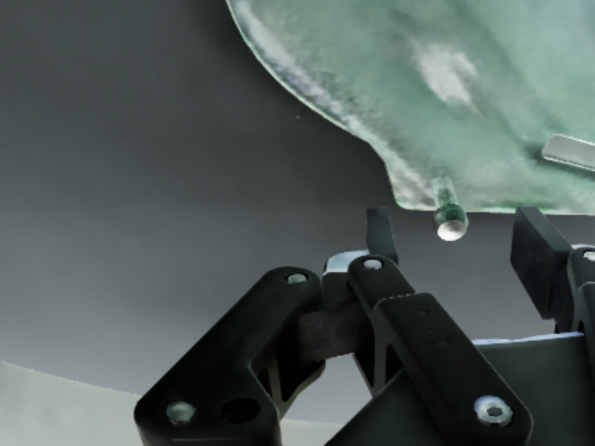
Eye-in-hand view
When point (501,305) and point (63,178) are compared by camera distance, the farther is point (501,305).
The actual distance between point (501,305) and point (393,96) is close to 15 centimetres.
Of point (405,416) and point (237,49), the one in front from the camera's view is point (405,416).
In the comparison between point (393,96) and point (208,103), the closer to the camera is point (393,96).
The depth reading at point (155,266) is 24 centimetres.
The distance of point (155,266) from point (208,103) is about 10 centimetres.
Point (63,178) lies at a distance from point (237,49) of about 10 centimetres.
